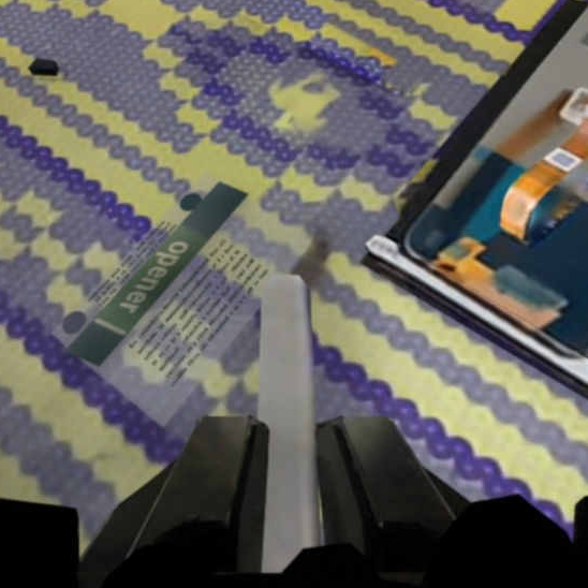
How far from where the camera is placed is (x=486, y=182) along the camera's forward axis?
0.567 ft

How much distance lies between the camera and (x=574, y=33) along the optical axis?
20.0 centimetres

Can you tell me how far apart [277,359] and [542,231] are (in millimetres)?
125

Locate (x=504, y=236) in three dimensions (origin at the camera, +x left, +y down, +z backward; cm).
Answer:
(-7.8, -2.1, -16.5)

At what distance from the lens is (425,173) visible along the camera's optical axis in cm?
17.9

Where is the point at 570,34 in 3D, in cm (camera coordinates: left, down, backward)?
(-12.4, -11.6, -20.0)

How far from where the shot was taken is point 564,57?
19.5 centimetres

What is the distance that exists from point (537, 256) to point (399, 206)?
0.172 ft

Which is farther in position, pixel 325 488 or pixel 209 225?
pixel 209 225

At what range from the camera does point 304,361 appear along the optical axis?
0.307 feet

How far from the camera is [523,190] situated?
15.3 cm

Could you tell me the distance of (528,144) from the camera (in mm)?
179

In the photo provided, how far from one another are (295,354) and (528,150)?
0.144 metres

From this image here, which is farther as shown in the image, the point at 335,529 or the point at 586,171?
the point at 586,171

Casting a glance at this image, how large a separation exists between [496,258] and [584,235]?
0.035m

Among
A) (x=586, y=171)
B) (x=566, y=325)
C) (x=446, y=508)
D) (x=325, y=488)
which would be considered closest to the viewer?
(x=446, y=508)

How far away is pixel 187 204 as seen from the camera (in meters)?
0.176
